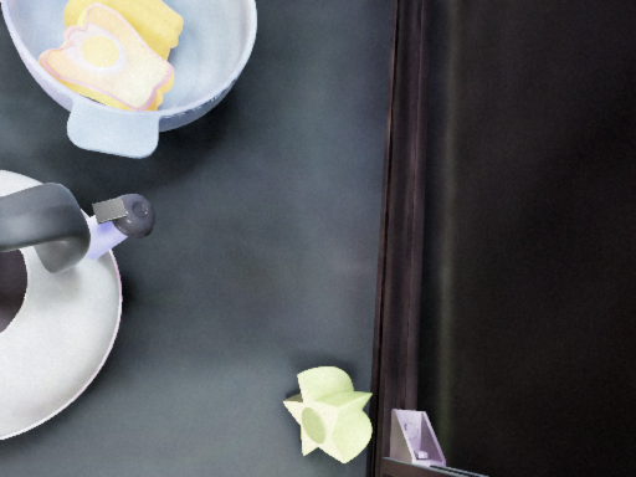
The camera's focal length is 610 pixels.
* **the spot at pixel (193,117) distance from viewpoint:** 11.7 inches.
* **distance the spot at pixel (575,45) to the spot at pixel (322,336):** 7.5 inches.
* **depth to the spot at pixel (170,394):** 12.0 inches.
